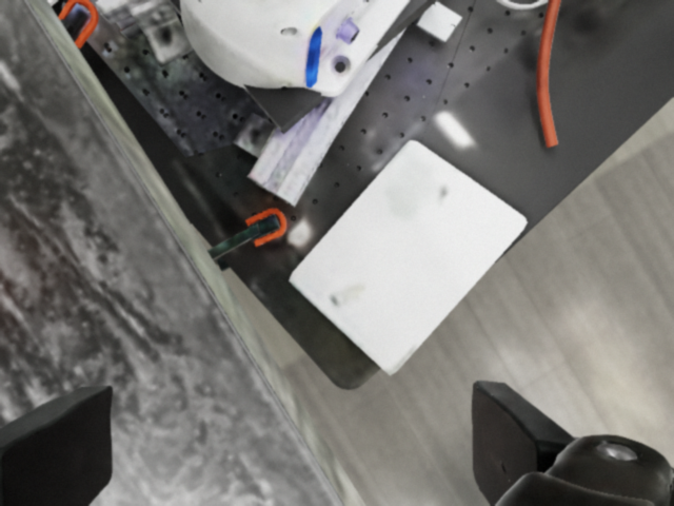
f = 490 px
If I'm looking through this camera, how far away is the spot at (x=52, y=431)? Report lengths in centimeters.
The camera is 8.5 centimeters from the spot at (x=52, y=431).
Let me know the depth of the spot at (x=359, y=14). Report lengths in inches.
About 15.3 inches from the camera.
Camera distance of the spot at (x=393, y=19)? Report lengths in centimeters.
That's 39.6 centimeters.
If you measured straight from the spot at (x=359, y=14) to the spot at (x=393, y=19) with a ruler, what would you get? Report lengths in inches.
I get 1.1 inches.
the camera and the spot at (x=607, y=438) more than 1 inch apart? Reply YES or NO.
YES
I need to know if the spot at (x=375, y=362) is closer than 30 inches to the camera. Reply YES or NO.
YES
